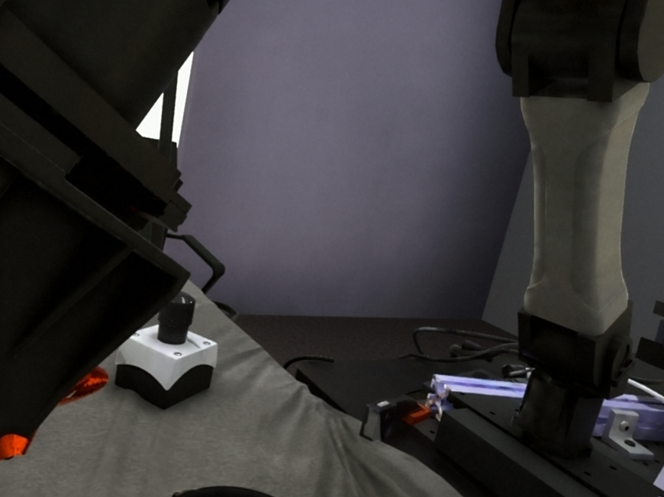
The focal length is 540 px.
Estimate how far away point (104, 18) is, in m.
0.145
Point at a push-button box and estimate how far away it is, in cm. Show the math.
Location: (172, 358)
Endpoints: (143, 328), (200, 391)
Size in the image = √((200 − 143)² + (391 − 328)²) = 85 px
True size ≈ 9.1 cm
Depth = focal length × true size ÷ size in the image = 540 × 9.1 ÷ 85 = 57.8 cm
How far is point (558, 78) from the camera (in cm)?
36.7
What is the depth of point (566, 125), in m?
0.365
